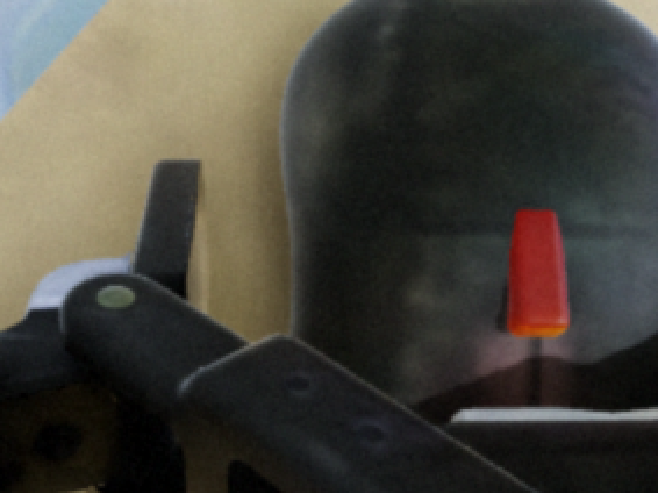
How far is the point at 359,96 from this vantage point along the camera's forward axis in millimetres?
148

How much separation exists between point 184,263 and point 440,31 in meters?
0.06

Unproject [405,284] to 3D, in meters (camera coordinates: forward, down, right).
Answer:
(0.136, 0.005, 0.010)

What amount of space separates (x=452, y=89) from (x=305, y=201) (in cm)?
2.7

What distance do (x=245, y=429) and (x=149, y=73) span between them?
0.11 metres

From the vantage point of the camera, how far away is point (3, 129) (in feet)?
0.58

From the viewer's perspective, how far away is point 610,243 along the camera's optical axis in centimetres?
13.7

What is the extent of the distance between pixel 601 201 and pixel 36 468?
79 millimetres

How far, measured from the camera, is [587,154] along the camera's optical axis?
141mm

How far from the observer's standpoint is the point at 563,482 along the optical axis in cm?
9.0

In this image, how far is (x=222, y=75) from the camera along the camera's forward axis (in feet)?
0.61

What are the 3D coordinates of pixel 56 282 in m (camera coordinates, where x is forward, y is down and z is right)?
(0.124, 0.004, -0.033)

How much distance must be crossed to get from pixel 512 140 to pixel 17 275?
0.276 feet

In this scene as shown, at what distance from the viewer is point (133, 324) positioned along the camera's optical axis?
0.11 metres

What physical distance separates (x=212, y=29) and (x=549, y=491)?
123 mm

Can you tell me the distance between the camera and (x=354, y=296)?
13.9 centimetres

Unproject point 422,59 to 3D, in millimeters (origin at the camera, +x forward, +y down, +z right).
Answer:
(150, -27, 13)

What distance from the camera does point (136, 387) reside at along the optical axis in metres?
0.10
